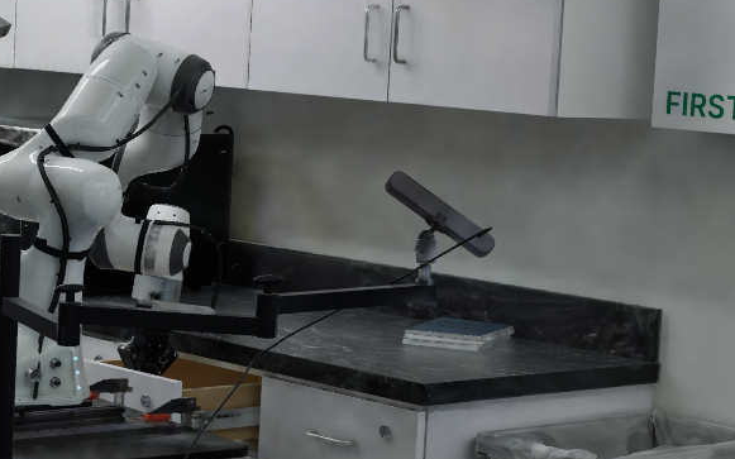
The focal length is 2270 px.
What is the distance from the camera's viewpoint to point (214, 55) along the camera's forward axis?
183.19 inches

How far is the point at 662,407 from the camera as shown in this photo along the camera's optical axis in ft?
13.88

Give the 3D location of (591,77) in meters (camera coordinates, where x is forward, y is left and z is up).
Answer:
(4.044, -0.399, 0.270)

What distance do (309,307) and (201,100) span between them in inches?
34.82

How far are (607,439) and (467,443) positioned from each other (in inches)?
12.15

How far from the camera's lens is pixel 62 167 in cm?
358.6

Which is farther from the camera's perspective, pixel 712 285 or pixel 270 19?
pixel 270 19

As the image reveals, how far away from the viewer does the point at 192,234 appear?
4904mm

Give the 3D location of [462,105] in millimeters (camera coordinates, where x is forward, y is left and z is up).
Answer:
(4134, -173, 226)

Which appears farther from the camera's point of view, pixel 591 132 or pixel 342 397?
pixel 591 132

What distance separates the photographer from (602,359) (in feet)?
13.86

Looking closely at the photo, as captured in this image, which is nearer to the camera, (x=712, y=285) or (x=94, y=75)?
(x=94, y=75)

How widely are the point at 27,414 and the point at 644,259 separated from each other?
1290mm

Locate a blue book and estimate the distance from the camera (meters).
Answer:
[464, 330], 4.326 meters

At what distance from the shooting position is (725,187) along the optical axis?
4.11m

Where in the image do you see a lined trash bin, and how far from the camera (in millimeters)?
[697,448], 3883 millimeters

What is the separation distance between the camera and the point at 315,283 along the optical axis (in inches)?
193.28

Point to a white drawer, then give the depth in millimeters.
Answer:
(385, 458), 3893 millimeters

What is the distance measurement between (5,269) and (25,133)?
151.2cm

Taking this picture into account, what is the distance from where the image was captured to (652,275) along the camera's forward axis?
4.24 metres
